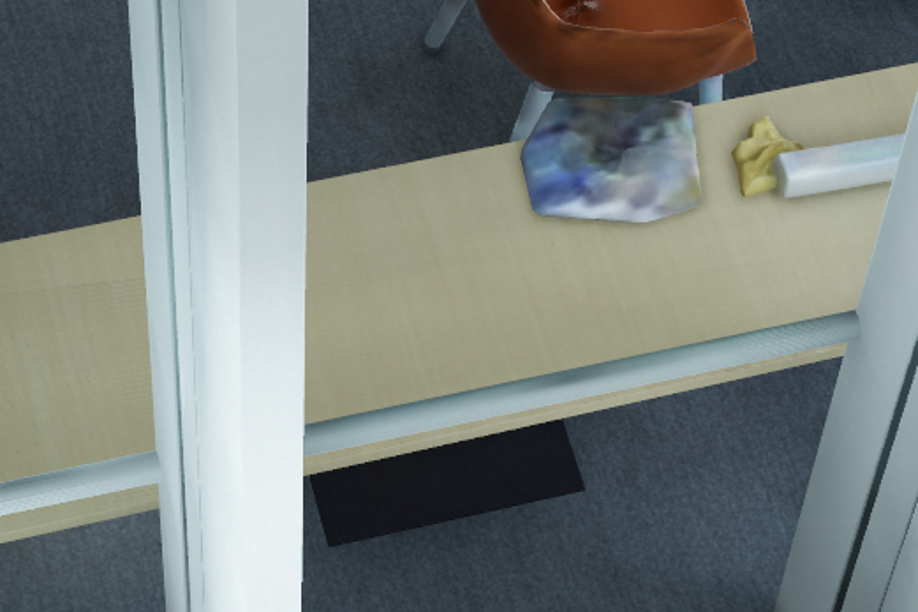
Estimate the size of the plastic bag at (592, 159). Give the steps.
Physical size ≈ 25.8 cm
Edge pixels: (520, 159), (697, 159)
Apparent size = 697 − 520 = 177 px
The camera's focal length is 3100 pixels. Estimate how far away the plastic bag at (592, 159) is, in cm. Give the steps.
Distance from the camera = focal length × physical size / apparent size = 3100 × 25.8 / 177 = 451.9 cm
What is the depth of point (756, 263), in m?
4.428
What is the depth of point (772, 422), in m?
5.108
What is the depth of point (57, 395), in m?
4.175
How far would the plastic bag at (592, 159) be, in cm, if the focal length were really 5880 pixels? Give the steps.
Distance from the camera = focal length × physical size / apparent size = 5880 × 25.8 / 177 = 857.1 cm
